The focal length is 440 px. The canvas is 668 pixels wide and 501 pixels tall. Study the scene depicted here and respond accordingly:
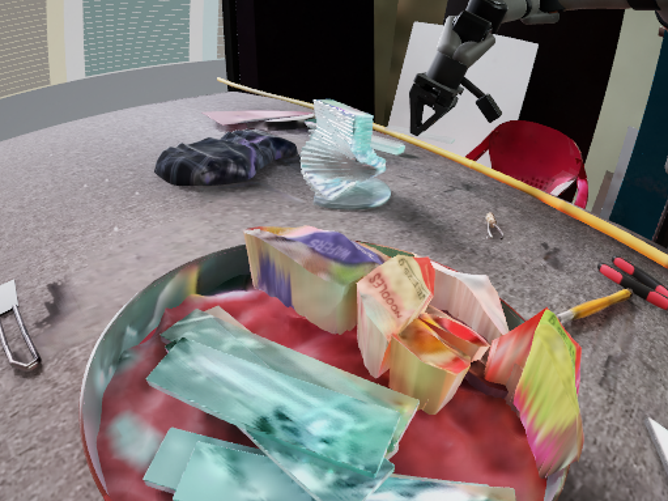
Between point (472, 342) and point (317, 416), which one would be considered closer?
point (317, 416)

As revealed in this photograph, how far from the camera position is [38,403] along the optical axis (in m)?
0.25

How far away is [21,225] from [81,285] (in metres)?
0.21

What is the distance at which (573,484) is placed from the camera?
0.22 meters

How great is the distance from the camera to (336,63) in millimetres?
2120

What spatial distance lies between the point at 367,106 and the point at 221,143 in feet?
6.01

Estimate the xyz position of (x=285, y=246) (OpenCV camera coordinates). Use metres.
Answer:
(-0.025, -0.002, 0.225)

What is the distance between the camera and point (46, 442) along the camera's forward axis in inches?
8.83

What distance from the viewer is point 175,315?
0.26 metres

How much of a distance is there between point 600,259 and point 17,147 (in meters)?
1.16

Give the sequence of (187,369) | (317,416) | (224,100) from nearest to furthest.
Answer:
(317,416) → (187,369) → (224,100)

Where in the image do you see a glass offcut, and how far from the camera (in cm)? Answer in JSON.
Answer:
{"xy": [307, 407], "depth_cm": 17.0}

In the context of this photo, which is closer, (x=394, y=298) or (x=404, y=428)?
(x=404, y=428)

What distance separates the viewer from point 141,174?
0.65m

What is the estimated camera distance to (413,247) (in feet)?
1.59

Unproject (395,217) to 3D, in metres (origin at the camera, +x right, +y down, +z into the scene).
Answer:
(0.078, -0.042, 0.553)

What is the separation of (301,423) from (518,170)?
148.7cm

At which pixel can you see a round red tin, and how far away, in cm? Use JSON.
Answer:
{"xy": [103, 364], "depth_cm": 19.9}

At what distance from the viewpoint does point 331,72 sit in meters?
2.12
